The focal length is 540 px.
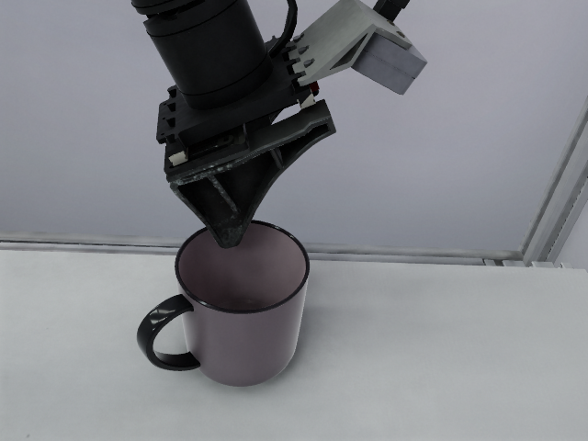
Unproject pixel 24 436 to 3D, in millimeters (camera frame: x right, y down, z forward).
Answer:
(-174, 140, 346)

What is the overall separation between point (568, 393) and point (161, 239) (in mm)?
390

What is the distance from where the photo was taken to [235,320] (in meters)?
0.330

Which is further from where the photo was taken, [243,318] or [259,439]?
[259,439]

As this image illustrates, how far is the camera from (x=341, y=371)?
0.402 metres

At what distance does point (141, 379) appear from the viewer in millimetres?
385

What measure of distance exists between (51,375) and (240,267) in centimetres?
15.5

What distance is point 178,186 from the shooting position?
0.312 metres

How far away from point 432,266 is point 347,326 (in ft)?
0.374

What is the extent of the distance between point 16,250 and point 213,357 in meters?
0.252

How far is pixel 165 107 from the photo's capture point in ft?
1.122

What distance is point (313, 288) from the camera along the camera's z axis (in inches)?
18.38

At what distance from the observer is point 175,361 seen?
363 mm

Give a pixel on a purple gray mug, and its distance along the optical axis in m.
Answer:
(259, 293), 0.436 m

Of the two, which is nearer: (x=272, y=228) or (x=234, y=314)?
(x=234, y=314)

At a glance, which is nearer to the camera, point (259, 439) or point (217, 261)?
point (259, 439)

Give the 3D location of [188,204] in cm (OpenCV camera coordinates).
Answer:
(-6.4, -1.0, 32.4)

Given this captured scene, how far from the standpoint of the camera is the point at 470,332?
0.440 m
